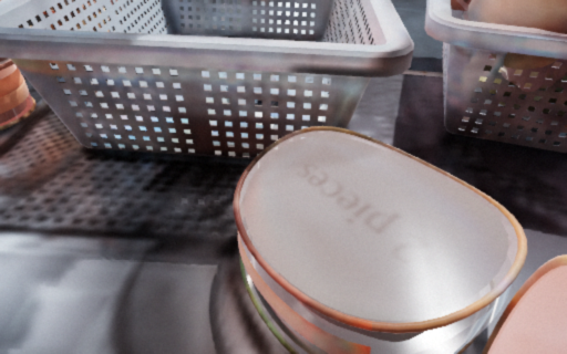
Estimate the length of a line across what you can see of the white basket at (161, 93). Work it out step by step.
Real span ≈ 25.4 cm
Edge pixels: (27, 79), (369, 79)
Span in the image = 369 − 27 = 342 px
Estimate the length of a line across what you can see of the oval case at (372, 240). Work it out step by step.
Real span ≈ 14.8 cm
Edge pixels: (238, 240), (526, 240)
Span in the image = 526 − 238 = 288 px
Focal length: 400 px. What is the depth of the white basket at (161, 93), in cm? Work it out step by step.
Depth = focal length × real span ÷ span in the image = 400 × 25.4 ÷ 342 = 29.7 cm
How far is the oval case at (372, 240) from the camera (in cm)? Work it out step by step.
Depth = focal length × real span ÷ span in the image = 400 × 14.8 ÷ 288 = 20.6 cm
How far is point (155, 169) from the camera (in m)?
0.350
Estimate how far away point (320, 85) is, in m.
0.293
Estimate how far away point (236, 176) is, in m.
0.347
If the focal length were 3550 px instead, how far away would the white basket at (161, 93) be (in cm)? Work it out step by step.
Depth = focal length × real span ÷ span in the image = 3550 × 25.4 ÷ 342 = 263.7 cm
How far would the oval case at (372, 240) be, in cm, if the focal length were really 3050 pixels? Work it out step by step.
Depth = focal length × real span ÷ span in the image = 3050 × 14.8 ÷ 288 = 156.7 cm
